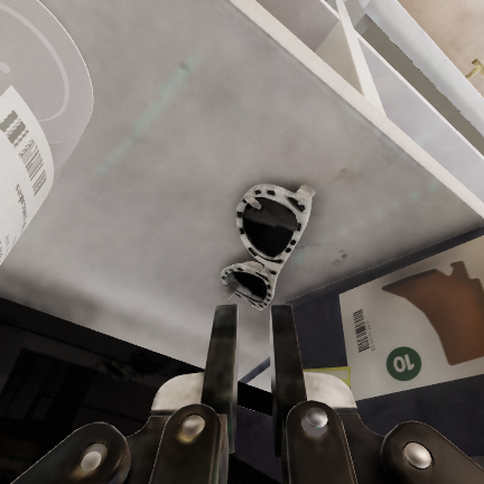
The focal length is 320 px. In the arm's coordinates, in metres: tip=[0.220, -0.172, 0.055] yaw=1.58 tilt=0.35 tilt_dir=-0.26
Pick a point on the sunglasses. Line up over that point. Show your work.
Sunglasses: at (263, 211)
Spot straight below the gripper: (273, 161)
Error right in the image ≈ -0.004 m
Error up in the image ≈ -0.028 m
Image right, in the arm's axes = (cos(yaw), sin(yaw)) = (cos(1.58), sin(1.58)) = (-0.009, 1.000)
Image up, in the arm's axes = (-sin(yaw), cos(yaw)) = (-1.000, -0.009)
Move = error right × image right + error up × image up = -0.004 × (-0.009, 1.000) + (-0.028) × (-1.000, -0.009) = (0.028, -0.004) m
Target = tip + move = (0.220, -0.172) + (0.028, -0.004) = (0.248, -0.176) m
Length of the move = √(0.028² + (-0.004)²) = 0.028 m
Lined up before the move (within 0.02 m)? 0.028 ≥ 0.02, so no
